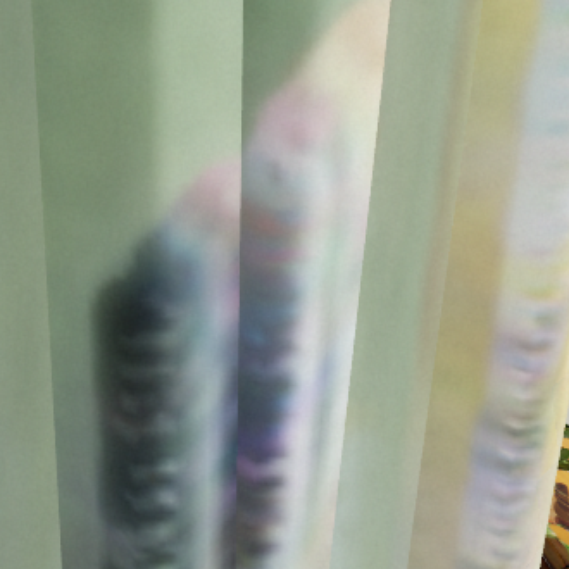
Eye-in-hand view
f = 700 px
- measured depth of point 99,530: 1.5 inches
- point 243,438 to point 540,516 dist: 1.1 inches
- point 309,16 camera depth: 1.3 inches
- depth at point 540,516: 2.1 inches
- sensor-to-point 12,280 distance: 1.7 inches
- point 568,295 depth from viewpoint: 1.8 inches
